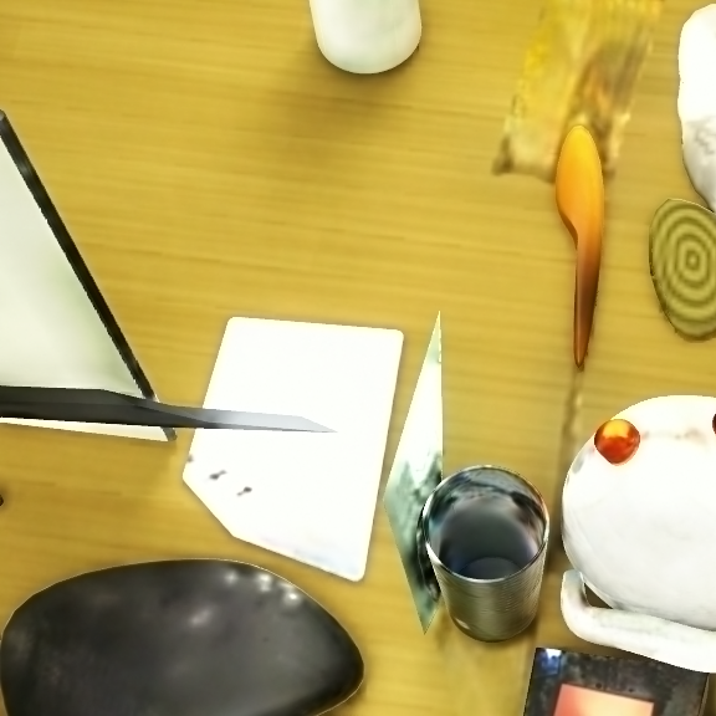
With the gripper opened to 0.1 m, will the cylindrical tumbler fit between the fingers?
yes

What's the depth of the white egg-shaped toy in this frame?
1.37 m

